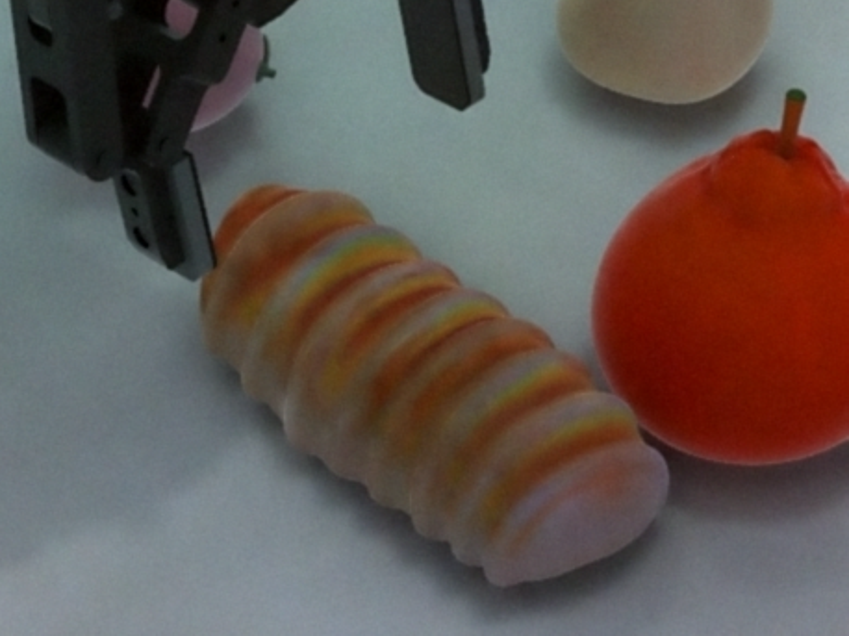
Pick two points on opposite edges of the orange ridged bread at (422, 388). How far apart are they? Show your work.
Actual span ≈ 6.1 cm
Endpoints: (357, 481), (489, 294)
Span in pixels = √((489 − 357)² + (481 − 294)²) = 229 px
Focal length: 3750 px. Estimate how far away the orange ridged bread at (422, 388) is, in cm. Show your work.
Depth = focal length × actual span ÷ span in pixels = 3750 × 6.1 ÷ 229 = 99.9 cm
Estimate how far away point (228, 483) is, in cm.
98.7
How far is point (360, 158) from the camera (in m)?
1.072
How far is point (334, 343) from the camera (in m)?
0.975
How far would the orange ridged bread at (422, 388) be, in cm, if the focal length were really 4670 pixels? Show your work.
Depth = focal length × actual span ÷ span in pixels = 4670 × 6.1 ÷ 229 = 124.4 cm
